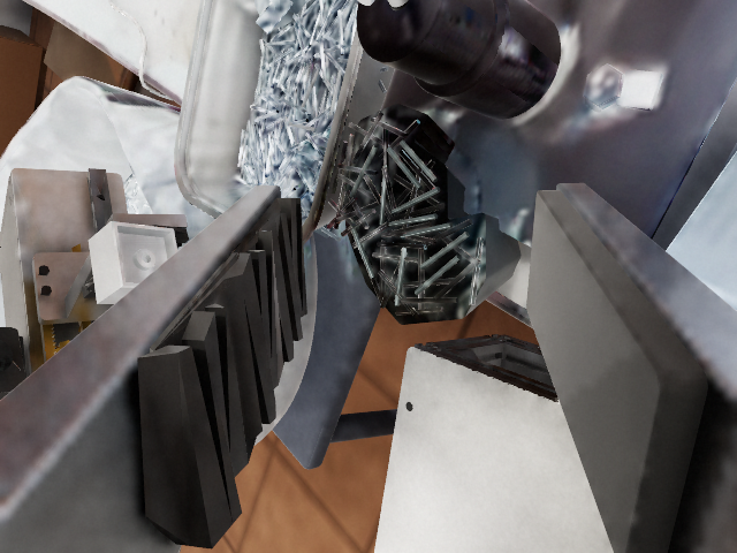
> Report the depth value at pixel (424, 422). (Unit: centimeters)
56.9 centimeters
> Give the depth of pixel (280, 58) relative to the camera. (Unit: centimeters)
32.0 centimeters
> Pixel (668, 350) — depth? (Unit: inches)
1.6 inches
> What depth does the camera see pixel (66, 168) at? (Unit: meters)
0.600 meters
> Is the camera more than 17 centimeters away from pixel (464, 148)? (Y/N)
Y
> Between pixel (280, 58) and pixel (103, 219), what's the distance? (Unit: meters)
0.137 meters
